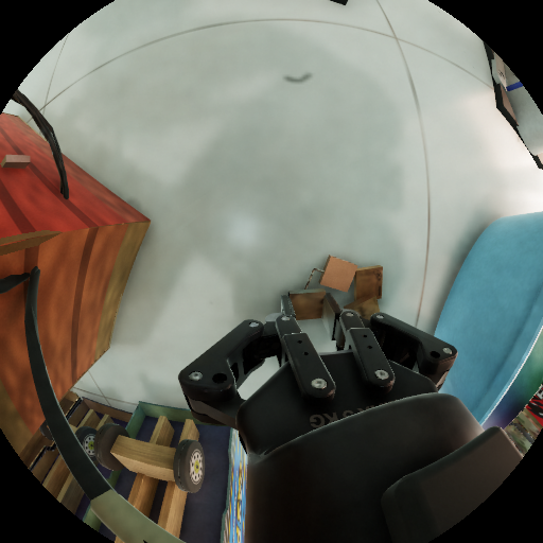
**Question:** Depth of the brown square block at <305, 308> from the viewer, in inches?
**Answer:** ~6.4 in.

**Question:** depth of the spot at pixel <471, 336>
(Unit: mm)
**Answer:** ~119 mm.

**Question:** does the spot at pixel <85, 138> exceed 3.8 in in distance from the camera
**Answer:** Yes.

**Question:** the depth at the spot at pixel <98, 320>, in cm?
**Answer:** ~13.4 cm.

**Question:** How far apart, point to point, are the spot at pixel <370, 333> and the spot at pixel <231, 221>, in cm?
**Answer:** ~11.7 cm.

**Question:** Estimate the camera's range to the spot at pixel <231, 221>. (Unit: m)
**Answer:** ~0.152 m.

